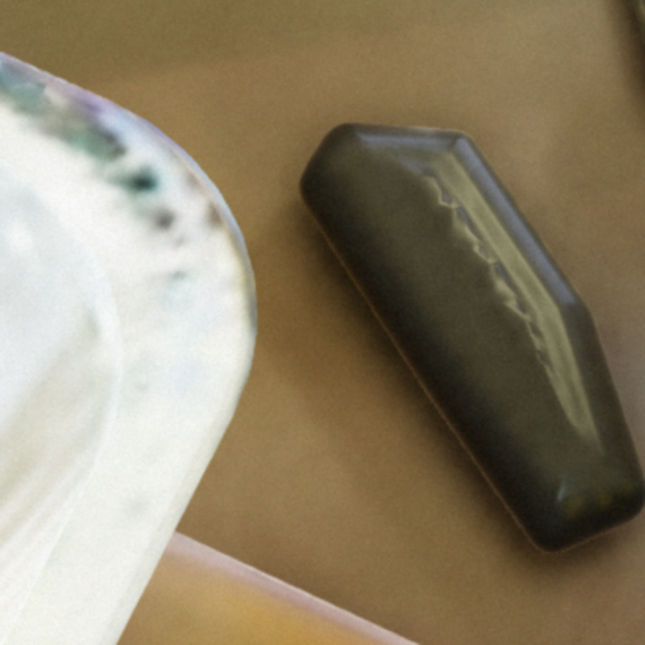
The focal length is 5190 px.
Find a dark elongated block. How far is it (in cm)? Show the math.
Location: (461, 343)
Opposite edges: (351, 121), (626, 523)
Size in pixels = √((626 - 351)² + (523 - 121)²) = 487 px
Physical size ≈ 14.6 cm
Distance from the camera = focal length · physical size / size in pixels = 5190 · 14.6 / 487 = 155.6 cm
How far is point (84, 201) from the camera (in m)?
0.794
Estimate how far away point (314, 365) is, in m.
1.542
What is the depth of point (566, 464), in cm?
149.4
